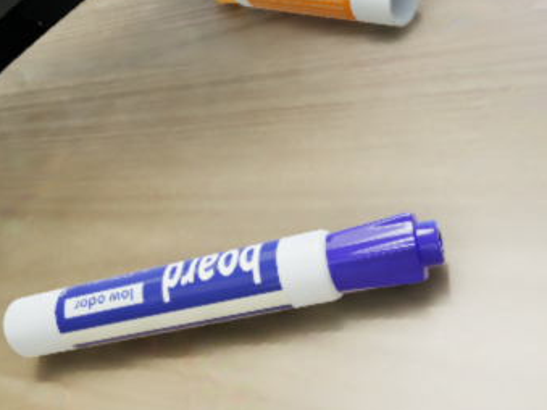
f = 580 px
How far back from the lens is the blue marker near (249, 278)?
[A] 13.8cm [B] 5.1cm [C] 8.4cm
[A]

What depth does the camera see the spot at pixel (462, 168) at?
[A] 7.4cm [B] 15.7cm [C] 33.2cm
[B]

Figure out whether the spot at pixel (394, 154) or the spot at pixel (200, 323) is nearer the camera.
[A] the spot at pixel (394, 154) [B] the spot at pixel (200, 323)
[B]

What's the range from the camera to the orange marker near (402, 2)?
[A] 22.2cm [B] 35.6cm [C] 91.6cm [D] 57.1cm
[A]

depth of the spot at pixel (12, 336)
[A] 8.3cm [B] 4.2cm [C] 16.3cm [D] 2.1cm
[C]

